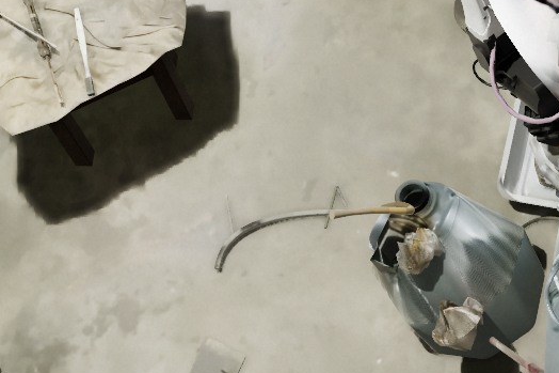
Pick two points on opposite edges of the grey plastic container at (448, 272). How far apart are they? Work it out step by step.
True span ~ 29.5 cm
Opposite edges: (371, 232), (536, 318)
Span in the image = sqrt((536 - 371)**2 + (318 - 232)**2) = 186 px
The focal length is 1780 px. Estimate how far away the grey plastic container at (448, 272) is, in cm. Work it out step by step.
Distance from the camera = focal length * true span / span in the image = 1780 * 29.5 / 186 = 282.3 cm
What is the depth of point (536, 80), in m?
2.618
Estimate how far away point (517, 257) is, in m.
2.773
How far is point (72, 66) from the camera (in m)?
2.755
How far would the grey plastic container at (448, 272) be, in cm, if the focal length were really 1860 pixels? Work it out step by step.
Distance from the camera = focal length * true span / span in the image = 1860 * 29.5 / 186 = 295.0 cm
